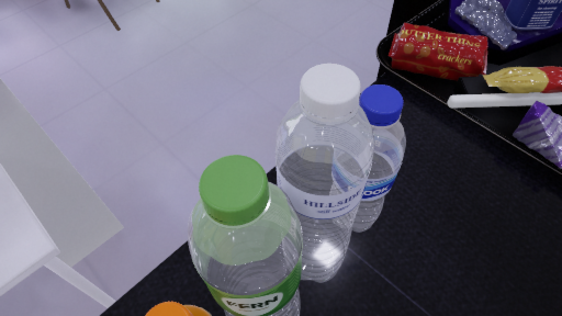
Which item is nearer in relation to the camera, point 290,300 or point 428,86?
point 290,300

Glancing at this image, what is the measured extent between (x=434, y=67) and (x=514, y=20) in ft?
0.445

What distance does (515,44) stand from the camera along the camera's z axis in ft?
1.693

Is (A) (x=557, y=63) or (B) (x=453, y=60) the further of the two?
(A) (x=557, y=63)

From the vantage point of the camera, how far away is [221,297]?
0.707ft

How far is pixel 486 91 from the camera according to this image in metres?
0.477

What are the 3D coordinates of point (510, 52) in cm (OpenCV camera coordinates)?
(31.8, -14.6, 52.6)

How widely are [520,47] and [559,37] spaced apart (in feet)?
0.254

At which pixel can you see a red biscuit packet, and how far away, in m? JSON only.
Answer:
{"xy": [429, 53], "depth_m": 0.499}

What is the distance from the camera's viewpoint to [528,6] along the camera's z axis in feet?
1.639

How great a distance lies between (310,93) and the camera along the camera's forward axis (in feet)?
0.621

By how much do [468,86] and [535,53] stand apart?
0.162 meters

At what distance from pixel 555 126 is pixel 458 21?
0.682 feet

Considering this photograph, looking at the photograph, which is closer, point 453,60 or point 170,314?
point 170,314

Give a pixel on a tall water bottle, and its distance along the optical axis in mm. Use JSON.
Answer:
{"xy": [245, 256], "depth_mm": 179}

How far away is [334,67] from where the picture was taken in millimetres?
200

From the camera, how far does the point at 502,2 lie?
0.571m

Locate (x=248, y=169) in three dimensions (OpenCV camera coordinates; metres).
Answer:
(-0.015, 0.005, 0.171)

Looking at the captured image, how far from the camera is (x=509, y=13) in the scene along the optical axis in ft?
1.746
